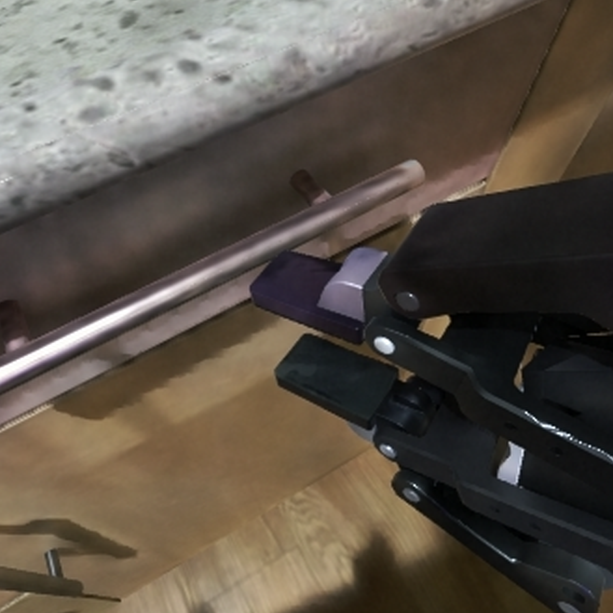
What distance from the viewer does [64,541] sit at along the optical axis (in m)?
0.390

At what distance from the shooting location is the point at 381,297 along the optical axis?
0.400 feet

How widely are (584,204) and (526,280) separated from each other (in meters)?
0.017

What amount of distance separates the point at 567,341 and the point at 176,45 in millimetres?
112

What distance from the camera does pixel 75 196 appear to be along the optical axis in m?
0.105

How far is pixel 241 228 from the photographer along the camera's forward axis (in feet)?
0.685

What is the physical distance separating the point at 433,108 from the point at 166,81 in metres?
0.152

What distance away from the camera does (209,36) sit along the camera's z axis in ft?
0.362

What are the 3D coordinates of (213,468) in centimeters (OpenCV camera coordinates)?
(-9.2, 14.3, 45.7)

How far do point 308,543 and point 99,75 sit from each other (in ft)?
2.862

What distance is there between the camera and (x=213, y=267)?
0.172 metres

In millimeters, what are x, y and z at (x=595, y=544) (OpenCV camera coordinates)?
(60, 50, 126)

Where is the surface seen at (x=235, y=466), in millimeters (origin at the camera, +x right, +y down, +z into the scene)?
(-77, 151, 492)

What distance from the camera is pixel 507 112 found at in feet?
0.863

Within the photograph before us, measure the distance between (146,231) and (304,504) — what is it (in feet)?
2.613

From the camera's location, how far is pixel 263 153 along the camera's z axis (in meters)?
0.181

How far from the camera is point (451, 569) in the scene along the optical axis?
0.862m
